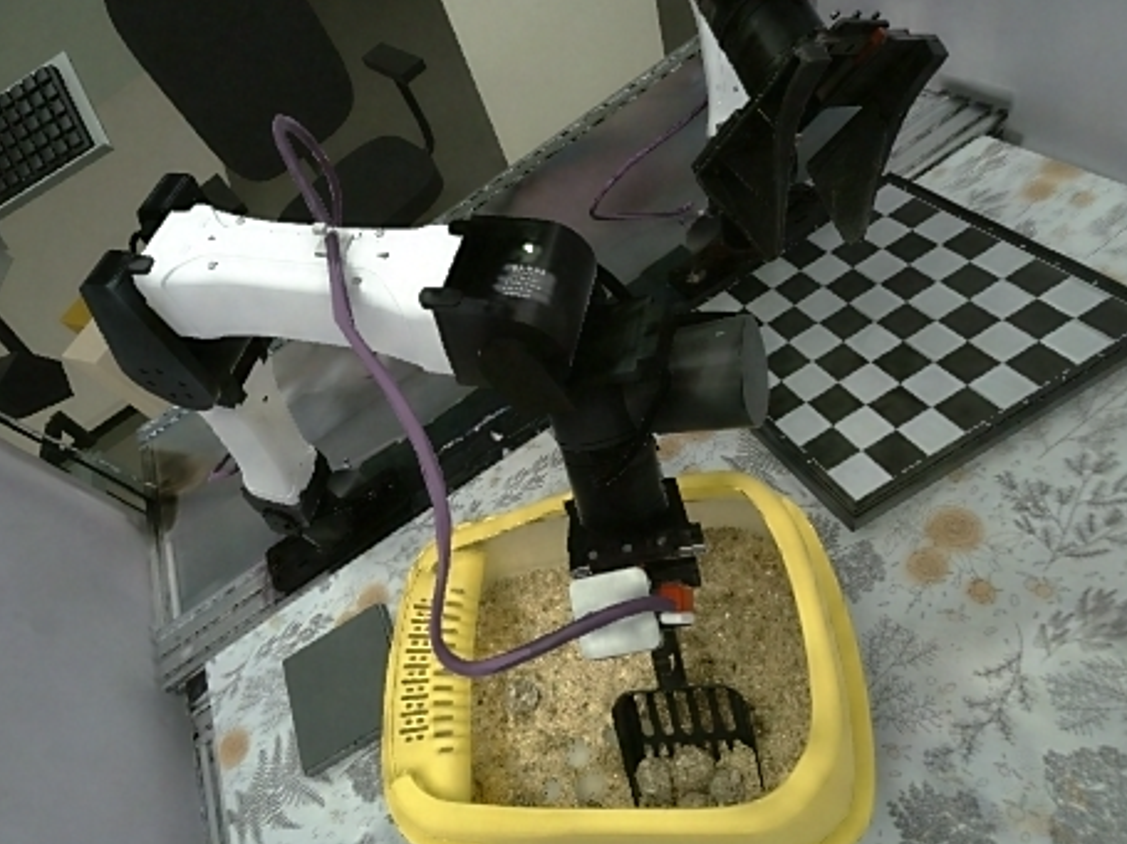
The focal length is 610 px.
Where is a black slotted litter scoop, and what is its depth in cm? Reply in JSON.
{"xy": [670, 681], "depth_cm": 46.3}
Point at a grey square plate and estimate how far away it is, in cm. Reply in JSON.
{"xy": [330, 664], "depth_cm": 65.0}
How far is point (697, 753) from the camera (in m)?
0.471
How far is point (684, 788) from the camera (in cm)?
47.6
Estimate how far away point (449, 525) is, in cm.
23.2
